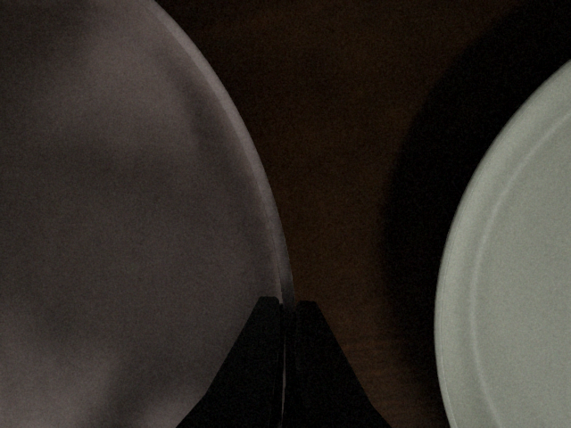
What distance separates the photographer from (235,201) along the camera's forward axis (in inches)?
4.70

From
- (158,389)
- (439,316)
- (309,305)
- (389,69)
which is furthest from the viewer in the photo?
(389,69)

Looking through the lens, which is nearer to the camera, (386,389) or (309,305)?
(309,305)

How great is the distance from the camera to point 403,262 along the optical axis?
174 mm

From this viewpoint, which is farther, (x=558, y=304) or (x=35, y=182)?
(x=558, y=304)

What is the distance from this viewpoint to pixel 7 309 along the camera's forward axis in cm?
13.9

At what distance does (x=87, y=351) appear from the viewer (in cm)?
13.1

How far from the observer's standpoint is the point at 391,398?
177 mm

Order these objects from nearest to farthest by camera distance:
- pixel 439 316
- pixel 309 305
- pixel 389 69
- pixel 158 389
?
pixel 309 305 < pixel 158 389 < pixel 439 316 < pixel 389 69

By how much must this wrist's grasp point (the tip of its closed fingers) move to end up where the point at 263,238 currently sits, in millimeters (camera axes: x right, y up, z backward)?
(-5, 15, -13)

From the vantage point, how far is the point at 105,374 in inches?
5.11

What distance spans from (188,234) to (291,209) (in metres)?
0.061

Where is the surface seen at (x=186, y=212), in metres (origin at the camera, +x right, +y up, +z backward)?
(-0.023, 0.000, -0.123)

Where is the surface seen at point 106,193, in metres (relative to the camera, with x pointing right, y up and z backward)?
(-0.043, 0.005, -0.130)

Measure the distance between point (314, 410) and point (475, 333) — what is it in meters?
0.118

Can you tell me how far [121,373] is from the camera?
128 millimetres

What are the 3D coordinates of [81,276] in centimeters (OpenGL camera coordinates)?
(-5.0, -1.5, -13.2)

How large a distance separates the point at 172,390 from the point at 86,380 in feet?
0.078

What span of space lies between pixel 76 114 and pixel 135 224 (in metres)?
0.032

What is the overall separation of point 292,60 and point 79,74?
70 millimetres

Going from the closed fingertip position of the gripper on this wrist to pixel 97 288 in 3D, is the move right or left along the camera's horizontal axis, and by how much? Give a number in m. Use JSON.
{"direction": "left", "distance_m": 0.046}

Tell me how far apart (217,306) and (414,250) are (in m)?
0.078

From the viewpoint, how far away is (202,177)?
0.400 feet

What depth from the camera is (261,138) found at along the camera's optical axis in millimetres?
179

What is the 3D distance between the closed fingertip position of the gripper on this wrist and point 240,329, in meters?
0.020

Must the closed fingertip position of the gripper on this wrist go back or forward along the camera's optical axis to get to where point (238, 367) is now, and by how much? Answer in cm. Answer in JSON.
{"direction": "back", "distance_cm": 3.0}

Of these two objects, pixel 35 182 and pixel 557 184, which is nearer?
pixel 35 182
